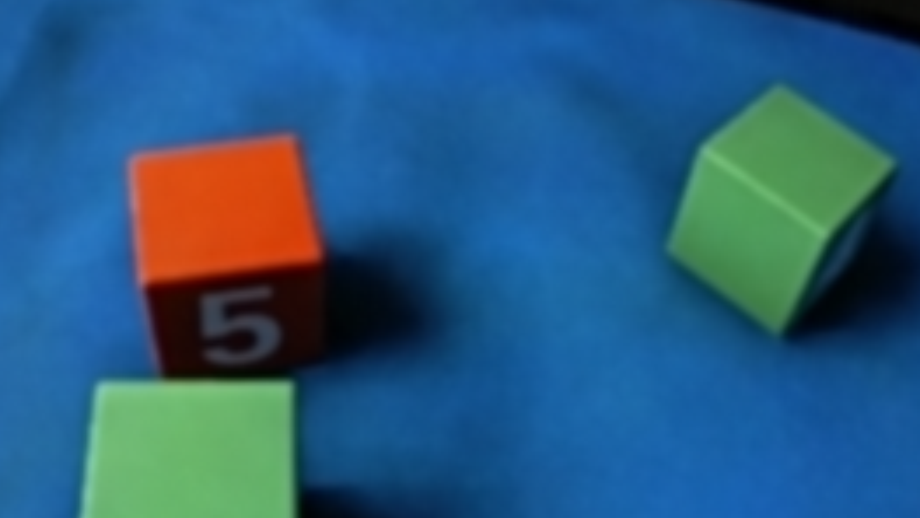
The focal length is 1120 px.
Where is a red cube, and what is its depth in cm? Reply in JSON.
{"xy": [229, 292], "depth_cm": 18.0}
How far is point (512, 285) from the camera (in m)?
0.215
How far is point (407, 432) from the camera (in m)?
0.191
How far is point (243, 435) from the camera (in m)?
0.157
